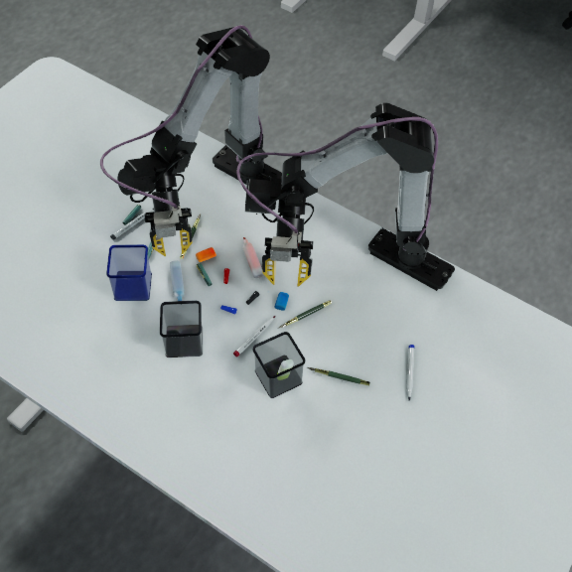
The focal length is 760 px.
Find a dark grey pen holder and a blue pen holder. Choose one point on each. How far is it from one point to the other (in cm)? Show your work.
Dark grey pen holder: at (183, 336), depth ≈ 154.2 cm
Blue pen holder: at (127, 269), depth ≈ 172.9 cm
Offset across the image ≈ 20.8 cm
Depth offset = 172.9 − 154.2 = 18.7 cm
Distance = √(offset across the image² + depth offset²) = √(20.8² + 18.7²) = 28.0 cm
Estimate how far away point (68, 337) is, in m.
1.638
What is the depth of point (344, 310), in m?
1.704
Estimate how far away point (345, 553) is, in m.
1.412
